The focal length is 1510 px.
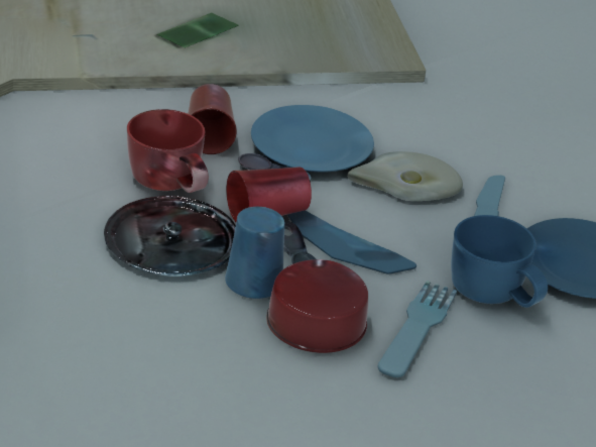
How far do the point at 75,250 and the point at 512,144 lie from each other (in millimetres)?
391

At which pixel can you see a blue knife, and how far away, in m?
(382, 260), 1.095 m

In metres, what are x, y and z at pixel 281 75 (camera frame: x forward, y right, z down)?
(1.290, -0.014, -0.126)

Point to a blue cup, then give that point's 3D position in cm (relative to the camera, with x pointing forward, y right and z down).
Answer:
[497,252], at (109.7, 14.6, 2.1)

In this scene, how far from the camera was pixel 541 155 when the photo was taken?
4.078 ft

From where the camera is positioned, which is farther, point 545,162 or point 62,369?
point 545,162

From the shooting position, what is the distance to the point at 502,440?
0.953 m

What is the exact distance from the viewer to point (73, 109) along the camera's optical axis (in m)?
1.230

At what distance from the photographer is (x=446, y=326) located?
1044 millimetres

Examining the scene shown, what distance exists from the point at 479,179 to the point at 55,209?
1.104 ft

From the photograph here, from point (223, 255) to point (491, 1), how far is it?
1.694 ft

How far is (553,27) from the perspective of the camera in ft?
4.717

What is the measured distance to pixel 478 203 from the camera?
1.170m

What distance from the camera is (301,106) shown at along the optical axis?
125.2 cm

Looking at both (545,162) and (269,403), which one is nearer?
(269,403)

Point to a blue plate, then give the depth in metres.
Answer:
(575, 248), 1.132 metres

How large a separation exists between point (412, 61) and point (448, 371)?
1.335 feet

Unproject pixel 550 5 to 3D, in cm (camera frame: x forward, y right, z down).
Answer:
(147.7, 24.7, -21.4)

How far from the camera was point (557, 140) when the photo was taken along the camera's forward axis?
1266 millimetres

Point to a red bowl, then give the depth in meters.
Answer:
[312,312], 0.994 meters

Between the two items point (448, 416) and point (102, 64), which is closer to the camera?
point (448, 416)

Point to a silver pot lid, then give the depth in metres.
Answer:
(209,231), 1.105 metres
